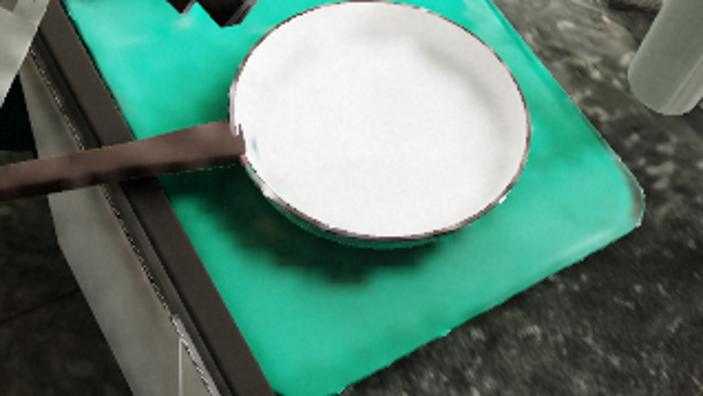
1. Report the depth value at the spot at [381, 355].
Approximately 62 centimeters.
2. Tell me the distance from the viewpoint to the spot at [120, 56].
Approximately 70 centimeters.
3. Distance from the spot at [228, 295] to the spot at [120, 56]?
Approximately 19 centimeters.
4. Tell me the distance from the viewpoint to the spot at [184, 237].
Approximately 63 centimeters.
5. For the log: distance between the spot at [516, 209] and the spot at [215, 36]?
Approximately 24 centimeters.
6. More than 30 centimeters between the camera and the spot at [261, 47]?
Yes.
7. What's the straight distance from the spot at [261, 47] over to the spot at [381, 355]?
Approximately 22 centimeters.
